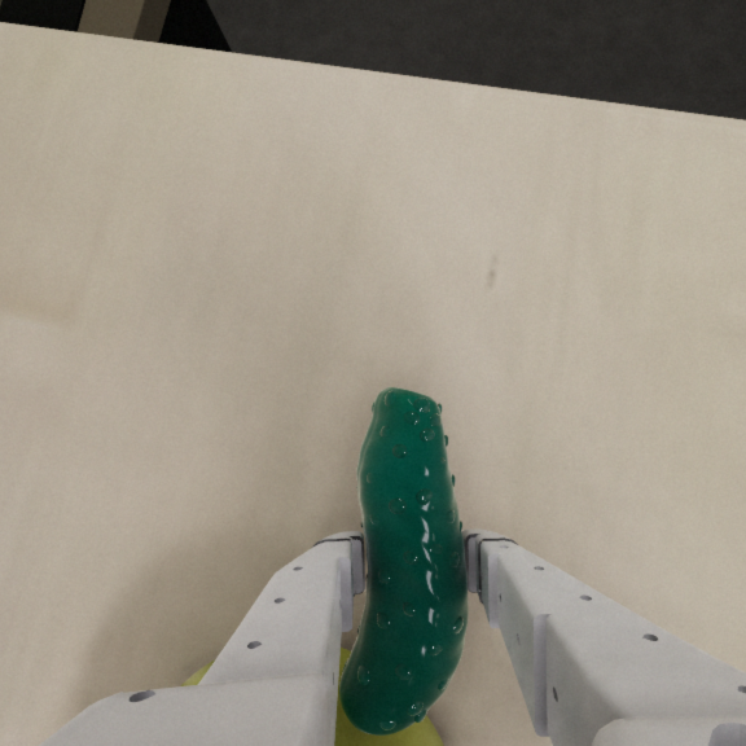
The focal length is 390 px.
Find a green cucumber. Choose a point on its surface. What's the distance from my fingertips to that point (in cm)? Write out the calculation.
Where the fingertips would meet: at (403, 545), depth ≈ 9.2 cm
Green cucumber: at (394, 466), depth ≈ 7.6 cm
Ahead = object depth − fingertip depth = 7.6 − 9.2 = -1.6 cm
Right of the fingertips ≈ -0.2 cm
Down from the fingertips ≈ -2.2 cm
Distance = √(ahead² + right² + down²) = √((-1.6)² + (-0.2)² + (-2.2)²) = 2.7 cm
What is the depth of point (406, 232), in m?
0.136
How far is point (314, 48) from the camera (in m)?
1.011
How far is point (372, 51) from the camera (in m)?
1.001
